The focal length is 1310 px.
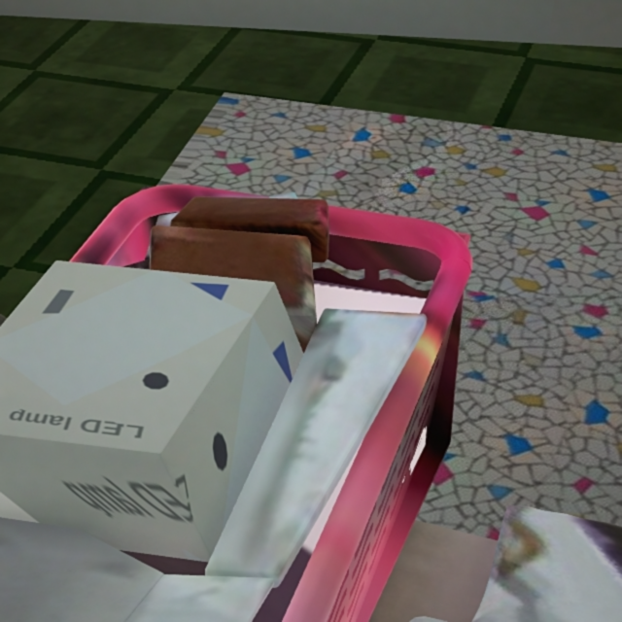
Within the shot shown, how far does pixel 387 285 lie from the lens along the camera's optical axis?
0.580 meters

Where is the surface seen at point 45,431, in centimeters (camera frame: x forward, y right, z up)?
(41.9, -8.5, -3.9)

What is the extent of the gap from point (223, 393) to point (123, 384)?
1.35 inches

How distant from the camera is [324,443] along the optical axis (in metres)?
0.448

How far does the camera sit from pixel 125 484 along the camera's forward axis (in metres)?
0.418

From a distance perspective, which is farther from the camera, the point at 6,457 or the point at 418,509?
the point at 418,509

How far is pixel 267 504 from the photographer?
431mm

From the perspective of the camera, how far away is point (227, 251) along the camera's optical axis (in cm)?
53.8

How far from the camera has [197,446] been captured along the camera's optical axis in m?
0.430

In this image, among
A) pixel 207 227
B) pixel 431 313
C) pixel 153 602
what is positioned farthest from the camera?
pixel 207 227

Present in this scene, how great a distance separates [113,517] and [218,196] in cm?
19.9

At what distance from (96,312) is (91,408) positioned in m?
0.062

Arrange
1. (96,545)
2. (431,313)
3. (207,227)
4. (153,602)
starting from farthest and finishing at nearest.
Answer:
(207,227), (431,313), (96,545), (153,602)

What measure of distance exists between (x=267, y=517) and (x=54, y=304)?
0.123 metres

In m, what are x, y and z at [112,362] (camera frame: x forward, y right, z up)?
(0.453, -0.069, -0.018)

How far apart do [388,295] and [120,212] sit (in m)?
0.124

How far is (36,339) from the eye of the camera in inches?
18.37

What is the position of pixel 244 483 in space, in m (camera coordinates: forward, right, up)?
(0.455, -0.023, -0.060)

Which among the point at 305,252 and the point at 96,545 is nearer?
the point at 96,545

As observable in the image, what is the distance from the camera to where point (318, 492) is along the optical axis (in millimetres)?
431

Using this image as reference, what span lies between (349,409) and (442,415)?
14.8cm

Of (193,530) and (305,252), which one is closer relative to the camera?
(193,530)

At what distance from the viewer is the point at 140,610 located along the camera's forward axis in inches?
15.59
